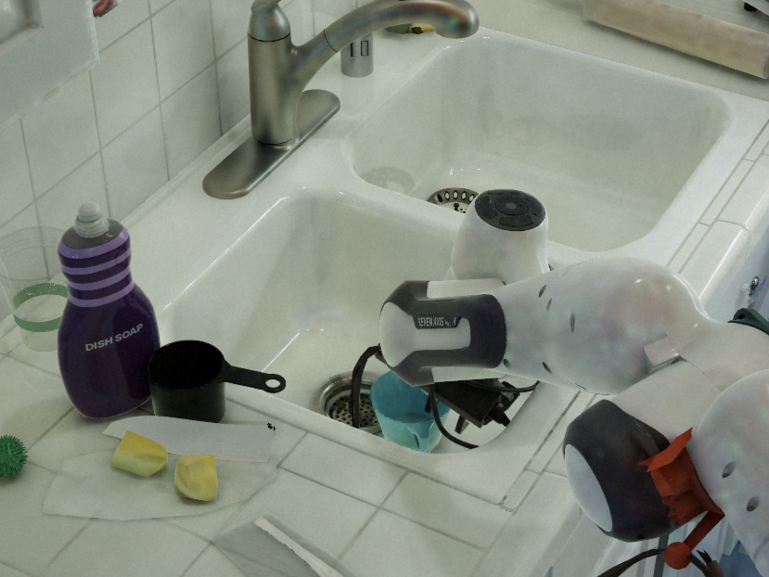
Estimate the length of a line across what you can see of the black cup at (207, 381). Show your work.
Real span ≈ 13.8 cm
Opposite edges: (146, 374), (281, 391)
Span in the image = √((281 − 146)² + (391 − 374)²) = 136 px
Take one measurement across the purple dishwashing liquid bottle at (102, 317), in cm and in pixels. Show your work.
Real span ≈ 9.6 cm
Opposite edges: (61, 317), (156, 317)
Span in the image = 156 − 61 = 95 px
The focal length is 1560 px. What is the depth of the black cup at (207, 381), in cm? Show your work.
Depth = focal length × real span ÷ span in the image = 1560 × 13.8 ÷ 136 = 158.3 cm
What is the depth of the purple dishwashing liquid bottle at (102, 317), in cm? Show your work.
Depth = focal length × real span ÷ span in the image = 1560 × 9.6 ÷ 95 = 157.6 cm
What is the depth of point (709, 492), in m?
1.035
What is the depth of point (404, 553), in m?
1.400
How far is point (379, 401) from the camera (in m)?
1.808
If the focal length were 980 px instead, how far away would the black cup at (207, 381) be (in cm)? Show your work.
Depth = focal length × real span ÷ span in the image = 980 × 13.8 ÷ 136 = 99.4 cm
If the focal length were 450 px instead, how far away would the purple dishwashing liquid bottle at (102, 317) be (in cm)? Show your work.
Depth = focal length × real span ÷ span in the image = 450 × 9.6 ÷ 95 = 45.5 cm
